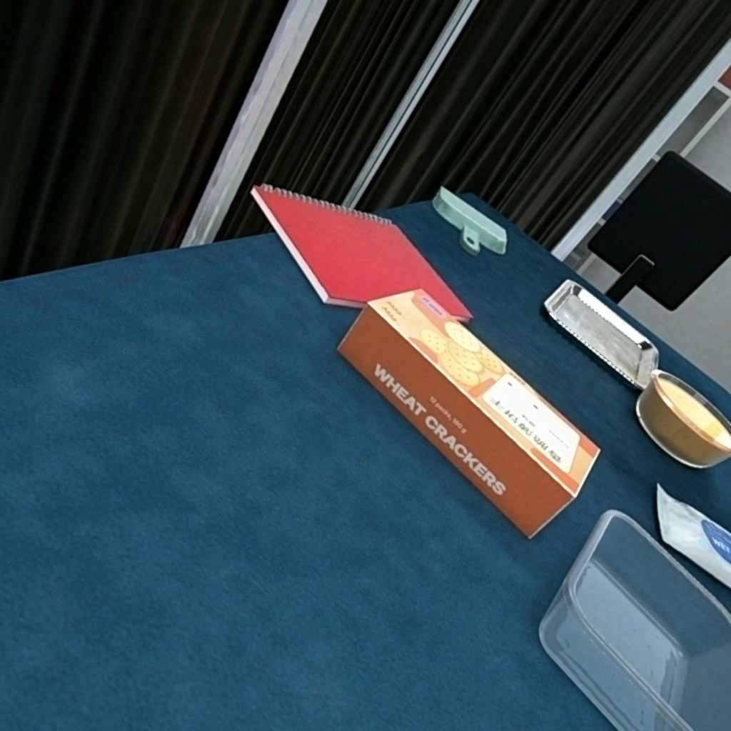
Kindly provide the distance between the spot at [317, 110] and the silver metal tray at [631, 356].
About 57.5 centimetres.
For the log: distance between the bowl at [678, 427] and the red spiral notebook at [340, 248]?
About 41.8 centimetres apart.
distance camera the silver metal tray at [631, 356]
92.1 centimetres from the camera.
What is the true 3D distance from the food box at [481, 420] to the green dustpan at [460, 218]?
I'd say 57.1 centimetres.
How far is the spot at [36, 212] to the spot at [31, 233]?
It's about 2.2 centimetres.
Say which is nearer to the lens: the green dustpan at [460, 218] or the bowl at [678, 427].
That would be the bowl.
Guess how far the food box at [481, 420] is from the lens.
Looks like 42.9 centimetres.
